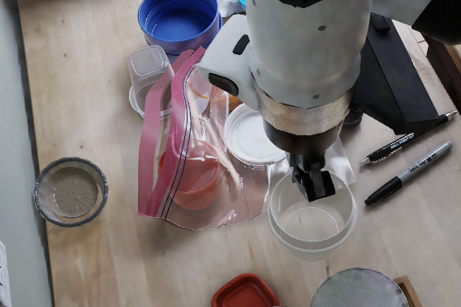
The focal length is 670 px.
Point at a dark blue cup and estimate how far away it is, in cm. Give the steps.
Location: (173, 19)
Edge pixels: (138, 22), (218, 14)
Size in the image = sqrt((218 - 138)**2 + (22 - 14)**2) = 80 px
Physical size ~ 10.9 cm
Distance = focal length * physical size / size in the image = 670 * 10.9 / 80 = 91.3 cm
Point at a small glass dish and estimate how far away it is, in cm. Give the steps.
Location: (76, 195)
Edge pixels: (33, 192), (107, 192)
Size in the image = 107 - 33 = 74 px
Physical size ~ 9.0 cm
Distance = focal length * physical size / size in the image = 670 * 9.0 / 74 = 81.5 cm
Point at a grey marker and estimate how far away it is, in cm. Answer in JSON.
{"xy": [424, 163], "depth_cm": 80.5}
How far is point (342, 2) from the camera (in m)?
0.413
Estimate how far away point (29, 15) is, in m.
1.007
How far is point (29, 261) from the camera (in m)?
0.717
